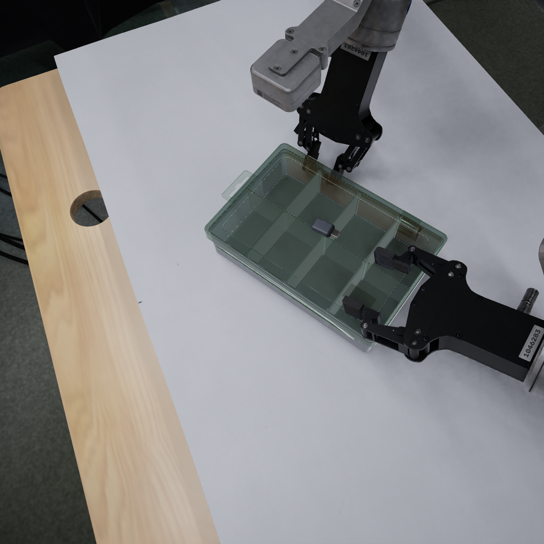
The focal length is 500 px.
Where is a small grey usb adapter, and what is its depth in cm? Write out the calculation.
Location: (320, 224)
Endpoints: (314, 223), (339, 235)
Span in pixels = sqrt((339 - 314)^2 + (235 - 223)^2) = 28 px
Real span ≈ 2.6 cm
Distance = focal length * real span / span in pixels = 500 * 2.6 / 28 = 46.4 cm
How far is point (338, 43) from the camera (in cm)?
39.0
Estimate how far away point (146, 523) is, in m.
0.439
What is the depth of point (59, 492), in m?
1.075
